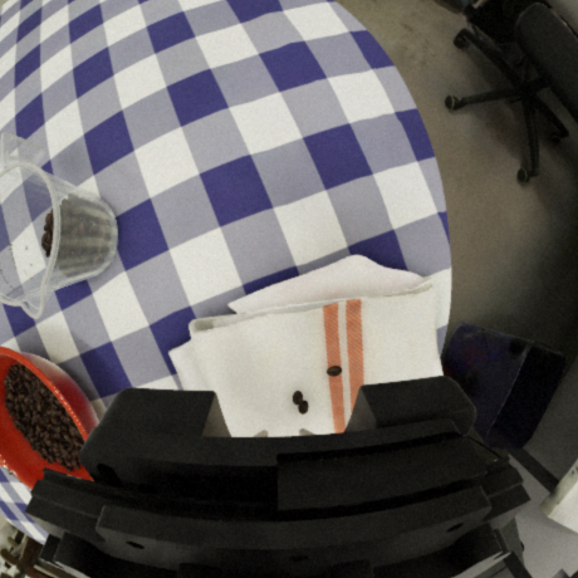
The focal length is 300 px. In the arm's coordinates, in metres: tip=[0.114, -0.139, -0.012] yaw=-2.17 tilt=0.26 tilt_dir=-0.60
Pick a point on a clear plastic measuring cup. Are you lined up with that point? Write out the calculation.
Clear plastic measuring cup: pixel (25, 273)
Where the gripper would land: (281, 399)
Gap right in the image ≈ -0.179 m
Gap up in the image ≈ 0.095 m
Image right, in the arm's axes = (cos(yaw), sin(yaw)) = (cos(-2.17), sin(-2.17)) = (-0.564, -0.826)
Image up, in the arm's axes = (-sin(yaw), cos(yaw)) = (0.826, -0.564)
Move = gap right × image right + gap up × image up = -0.179 × (-0.564, -0.826) + 0.095 × (0.826, -0.564) = (0.179, 0.094) m
Target = tip + move = (0.114, -0.139) + (0.179, 0.094) = (0.293, -0.045) m
Length of the move = √(0.179² + 0.094²) = 0.202 m
Lined up (within 0.02 m)? 0.202 ≥ 0.02, so no
